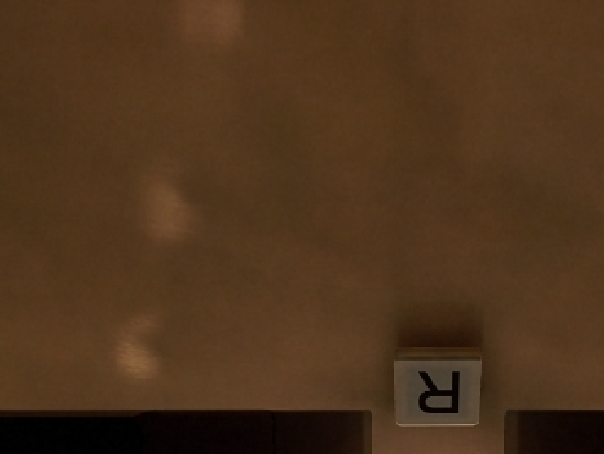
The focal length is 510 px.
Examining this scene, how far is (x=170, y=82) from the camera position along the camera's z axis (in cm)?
9.9

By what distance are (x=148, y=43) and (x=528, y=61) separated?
65 millimetres

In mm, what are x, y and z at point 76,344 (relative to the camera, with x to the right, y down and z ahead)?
(-46, 26, 124)

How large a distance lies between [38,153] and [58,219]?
1.3 centimetres

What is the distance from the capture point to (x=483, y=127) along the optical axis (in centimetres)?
8.8

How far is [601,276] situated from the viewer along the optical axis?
0.09 metres

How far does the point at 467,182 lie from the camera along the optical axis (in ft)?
0.30

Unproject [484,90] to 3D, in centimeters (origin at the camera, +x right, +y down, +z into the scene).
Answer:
(3.3, -2.4, 8.6)

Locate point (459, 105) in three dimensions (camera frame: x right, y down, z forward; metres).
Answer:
(0.029, -0.021, 0.088)

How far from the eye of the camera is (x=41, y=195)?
0.11m

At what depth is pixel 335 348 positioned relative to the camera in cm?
11.1

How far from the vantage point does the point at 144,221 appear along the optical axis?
4.32 inches

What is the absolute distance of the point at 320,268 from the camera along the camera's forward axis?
10.5cm

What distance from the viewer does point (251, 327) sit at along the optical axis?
0.11m
